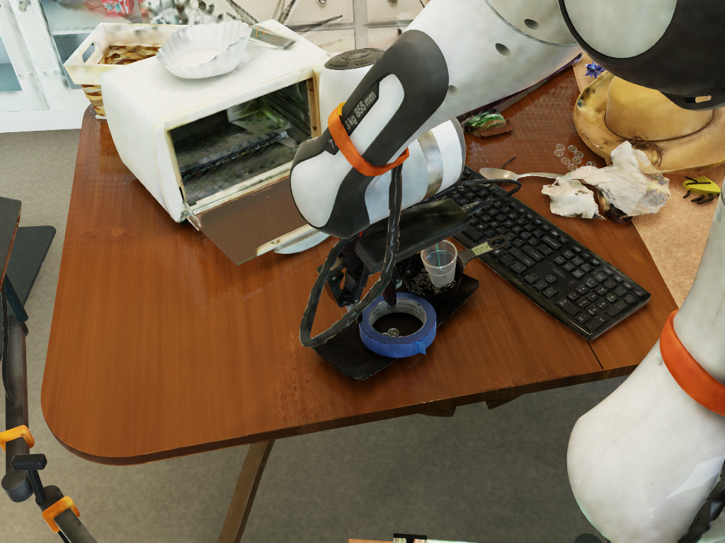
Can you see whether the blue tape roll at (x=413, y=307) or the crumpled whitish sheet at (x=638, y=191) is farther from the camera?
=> crumpled whitish sheet
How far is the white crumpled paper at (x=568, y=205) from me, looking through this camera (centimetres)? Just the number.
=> 122.7
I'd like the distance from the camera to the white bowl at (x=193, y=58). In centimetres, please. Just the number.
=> 125.7
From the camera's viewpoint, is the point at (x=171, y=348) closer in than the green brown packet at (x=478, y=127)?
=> Yes.
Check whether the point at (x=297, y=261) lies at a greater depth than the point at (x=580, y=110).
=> No.
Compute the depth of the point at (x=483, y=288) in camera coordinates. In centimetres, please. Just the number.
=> 110.9
